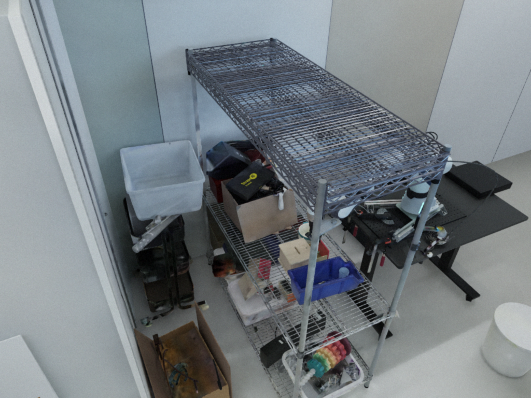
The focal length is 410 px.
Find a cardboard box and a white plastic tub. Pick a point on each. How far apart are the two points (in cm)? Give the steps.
Cardboard box: pixel (267, 213), depth ≈ 232.4 cm
White plastic tub: pixel (173, 176), depth ≈ 259.8 cm
Difference across the image ≈ 63.1 cm
Depth difference = 259.8 − 232.4 = 27.4 cm
Total distance = √(difference across the image² + depth difference²) = √(63.1² + 27.4²) = 68.8 cm
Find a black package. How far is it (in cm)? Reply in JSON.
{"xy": [262, 175], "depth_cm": 237.3}
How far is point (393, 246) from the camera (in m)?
2.255
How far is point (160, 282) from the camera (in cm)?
274.9
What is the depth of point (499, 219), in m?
2.467
